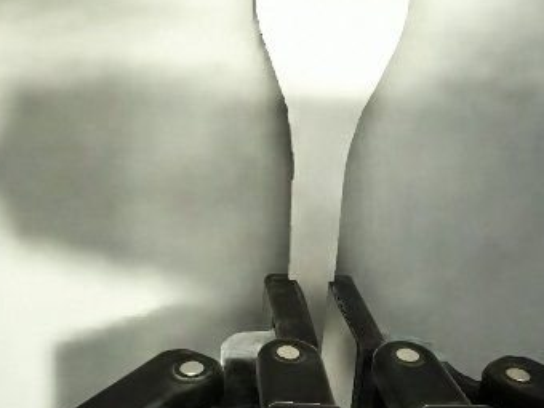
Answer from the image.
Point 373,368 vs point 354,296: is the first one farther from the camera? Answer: no
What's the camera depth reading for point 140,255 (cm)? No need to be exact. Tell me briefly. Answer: It's roughly 17 centimeters from the lens.
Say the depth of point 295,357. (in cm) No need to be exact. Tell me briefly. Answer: I'd estimate 12 centimeters.
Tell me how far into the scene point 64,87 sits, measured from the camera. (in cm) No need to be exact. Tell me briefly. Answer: Point 64,87 sits about 15 centimeters away.
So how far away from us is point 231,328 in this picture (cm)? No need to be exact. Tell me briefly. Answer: The camera is 18 centimeters from point 231,328.
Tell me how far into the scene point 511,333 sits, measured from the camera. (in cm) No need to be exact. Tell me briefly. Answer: Point 511,333 sits about 18 centimeters away.
